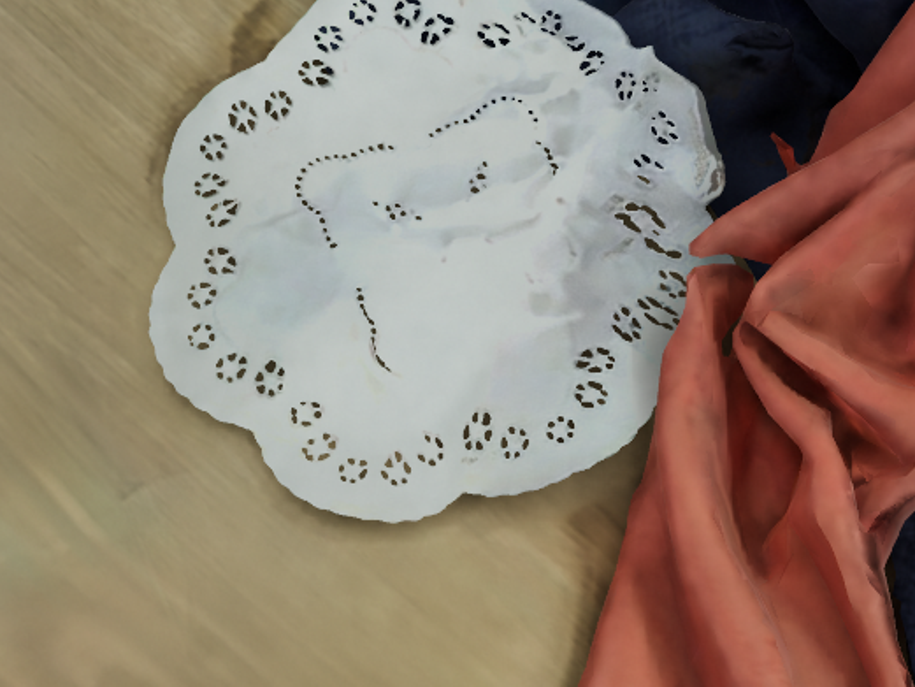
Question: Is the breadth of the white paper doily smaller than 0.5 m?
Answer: yes

